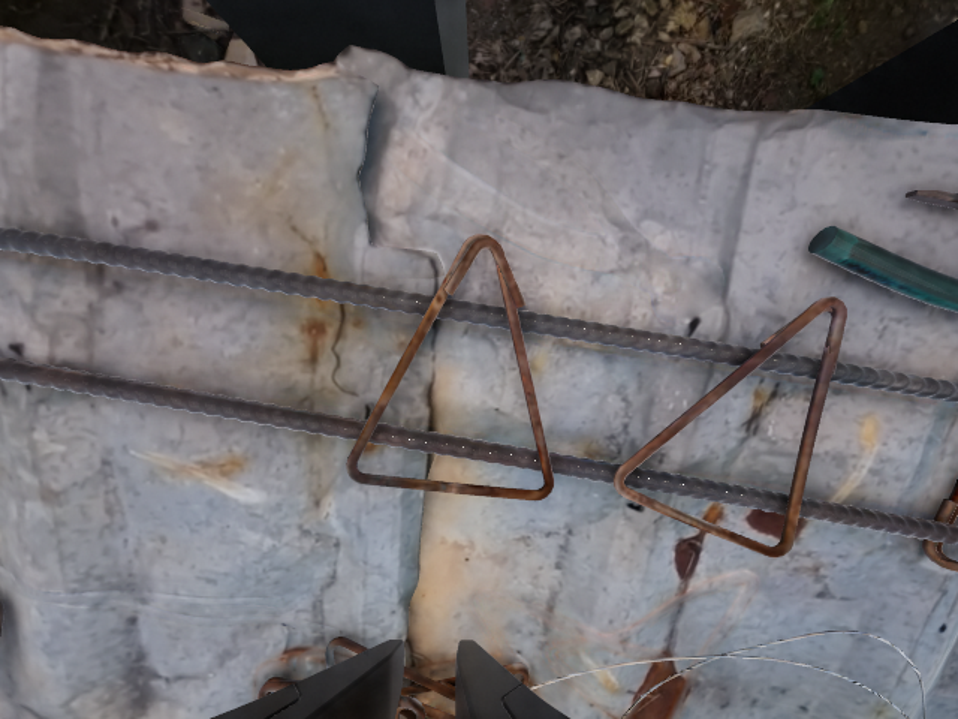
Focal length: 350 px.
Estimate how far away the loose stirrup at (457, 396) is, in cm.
17.6
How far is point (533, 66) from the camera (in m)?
1.028
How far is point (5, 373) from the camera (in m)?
0.176
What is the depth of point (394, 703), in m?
0.081
